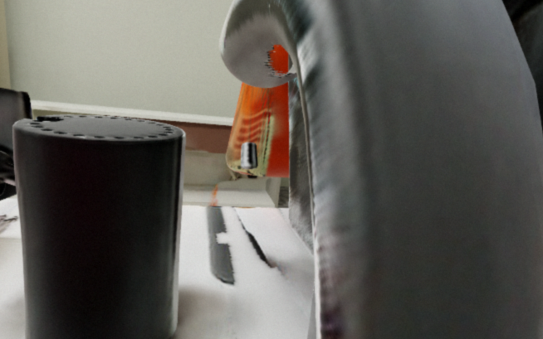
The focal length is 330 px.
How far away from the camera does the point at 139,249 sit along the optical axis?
0.092 m

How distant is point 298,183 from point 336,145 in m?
0.163

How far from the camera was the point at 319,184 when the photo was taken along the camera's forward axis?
4.0 cm

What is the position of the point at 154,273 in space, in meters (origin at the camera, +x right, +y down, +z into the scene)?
(-0.034, 0.031, 0.098)

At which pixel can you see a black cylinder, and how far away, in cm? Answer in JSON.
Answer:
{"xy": [109, 276], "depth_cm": 8.9}

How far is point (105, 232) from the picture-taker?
0.086m

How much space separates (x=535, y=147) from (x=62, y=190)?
0.092m

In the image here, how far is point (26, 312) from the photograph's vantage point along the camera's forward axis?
9.6 centimetres

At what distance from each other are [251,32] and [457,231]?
2.74 inches

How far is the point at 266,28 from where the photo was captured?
70 millimetres

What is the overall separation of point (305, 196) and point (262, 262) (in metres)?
0.045

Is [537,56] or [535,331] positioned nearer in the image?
[535,331]

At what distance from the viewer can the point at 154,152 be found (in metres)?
0.089

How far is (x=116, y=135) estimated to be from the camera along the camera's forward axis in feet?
0.290

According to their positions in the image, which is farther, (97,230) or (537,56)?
(97,230)

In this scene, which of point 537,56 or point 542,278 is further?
point 537,56

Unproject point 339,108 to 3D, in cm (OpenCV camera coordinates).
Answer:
(0.8, -0.7, 3.8)

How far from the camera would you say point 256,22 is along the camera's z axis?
7.6 centimetres
